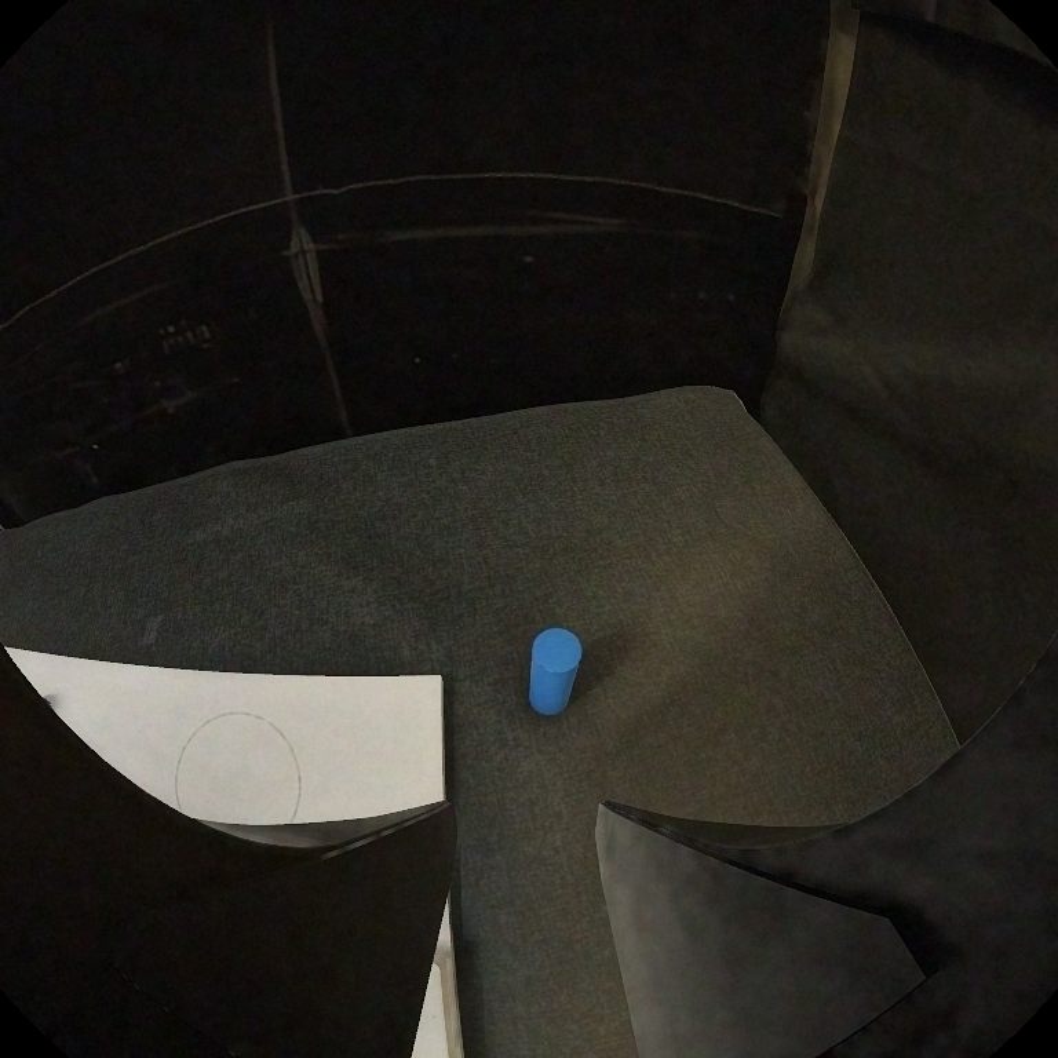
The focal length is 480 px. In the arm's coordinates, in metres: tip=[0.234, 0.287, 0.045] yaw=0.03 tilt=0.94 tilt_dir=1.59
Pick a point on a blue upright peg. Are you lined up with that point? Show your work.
Blue upright peg: at (547, 677)
Where the gripper would land if lowered vertically: (523, 832)
Gap right in the image ≈ 0.006 m
Gap up in the image ≈ 0.049 m
Image right, in the arm's axes = (cos(yaw), sin(yaw)) = (cos(0.03), sin(0.03)) = (1.000, 0.030)
Image up, in the arm's axes = (-sin(yaw), cos(yaw)) = (-0.030, 1.000)
Move = gap right × image right + gap up × image up = 0.006 × (1.000, 0.030) + 0.049 × (-0.030, 1.000) = (0.005, 0.049) m
Goal = tip + move = (0.234, 0.287) + (0.005, 0.049) = (0.239, 0.336) m
Length of the move = √(0.005² + 0.049²) = 0.049 m
Lined up (within 0.02 m)? 0.049 ≥ 0.02, so no
